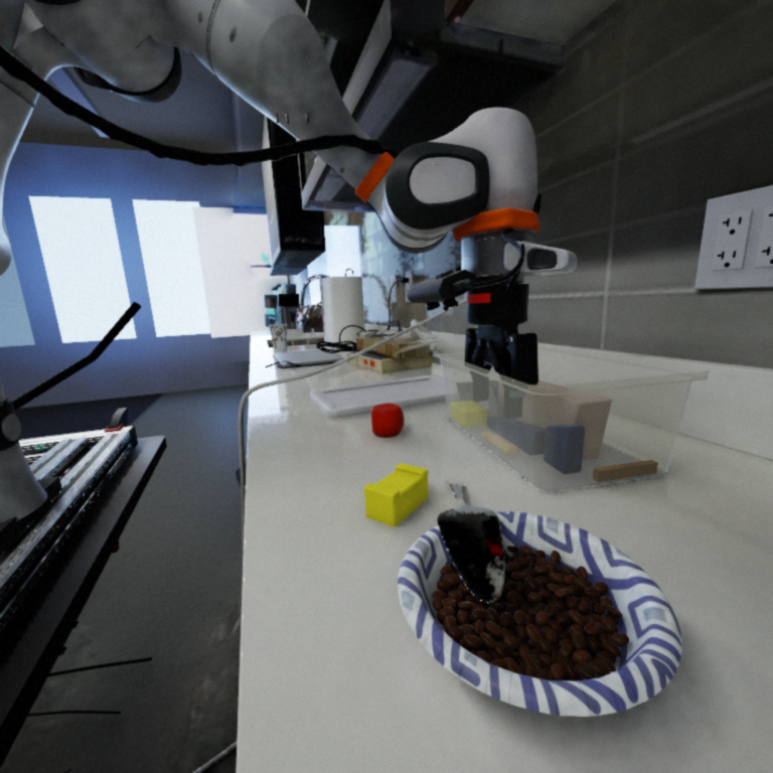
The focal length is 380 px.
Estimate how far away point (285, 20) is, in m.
0.372
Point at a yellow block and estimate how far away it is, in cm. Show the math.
Location: (404, 490)
Opposite edges: (366, 515), (427, 475)
Size in pixels = √((427 - 366)² + (515 - 475)²) = 73 px
Real size ≈ 7.4 cm
Distance = focal length × real size / size in pixels = 380 × 7.4 / 73 = 38.5 cm
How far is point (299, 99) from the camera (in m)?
0.421
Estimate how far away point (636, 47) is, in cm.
55.5
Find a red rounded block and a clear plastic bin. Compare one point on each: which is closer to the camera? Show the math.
Red rounded block: at (382, 416), depth ≈ 57.1 cm
Clear plastic bin: at (604, 404), depth ≈ 37.6 cm
Depths: 37.6 < 57.1
Closer to the camera: clear plastic bin
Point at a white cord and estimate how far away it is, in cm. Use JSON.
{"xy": [381, 342], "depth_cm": 96.8}
